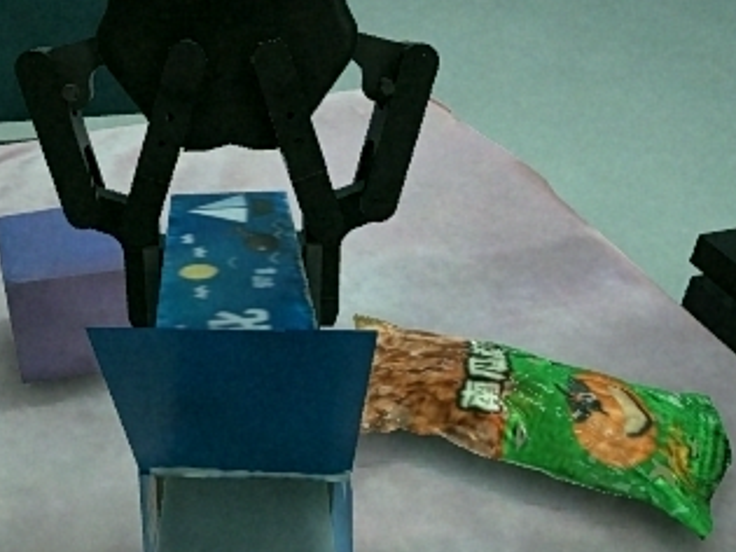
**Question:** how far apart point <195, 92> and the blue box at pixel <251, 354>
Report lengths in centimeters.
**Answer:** Somewhere around 15.2 centimetres.

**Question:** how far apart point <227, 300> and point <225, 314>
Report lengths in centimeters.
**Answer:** Somewhere around 1.0 centimetres.

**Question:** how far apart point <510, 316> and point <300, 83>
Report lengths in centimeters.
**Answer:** Somewhere around 32.7 centimetres.

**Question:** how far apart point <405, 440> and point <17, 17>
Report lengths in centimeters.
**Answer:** Somewhere around 101.7 centimetres.

